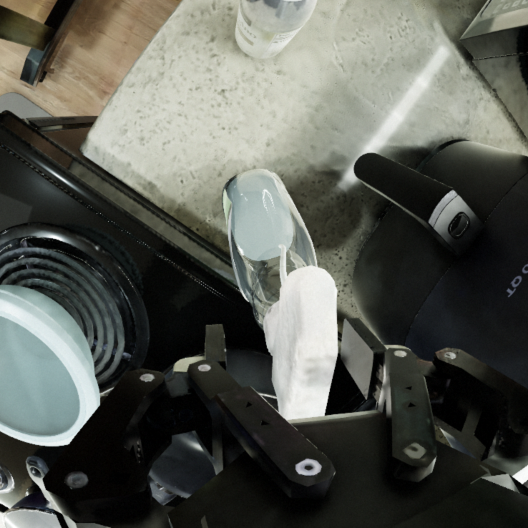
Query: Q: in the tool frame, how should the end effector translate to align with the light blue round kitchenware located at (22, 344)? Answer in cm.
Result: 19.7 centimeters left, 6.0 centimeters down
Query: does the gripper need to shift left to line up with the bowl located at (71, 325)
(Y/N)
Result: Y
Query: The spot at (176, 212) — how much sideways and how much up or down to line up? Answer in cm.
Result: 7.2 centimeters left, 3.6 centimeters up
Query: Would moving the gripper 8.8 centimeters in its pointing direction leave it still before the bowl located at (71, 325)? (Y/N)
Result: Y
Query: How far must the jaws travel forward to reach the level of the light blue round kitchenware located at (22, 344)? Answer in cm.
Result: 10.5 centimeters
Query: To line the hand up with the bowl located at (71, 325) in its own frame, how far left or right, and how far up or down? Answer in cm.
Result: 16.1 centimeters left, 5.4 centimeters down
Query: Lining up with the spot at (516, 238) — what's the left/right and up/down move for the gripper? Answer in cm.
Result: 18.0 centimeters right, 4.2 centimeters up
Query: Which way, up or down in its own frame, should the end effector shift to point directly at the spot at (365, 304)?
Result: Down
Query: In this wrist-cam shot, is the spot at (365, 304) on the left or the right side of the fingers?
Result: Right
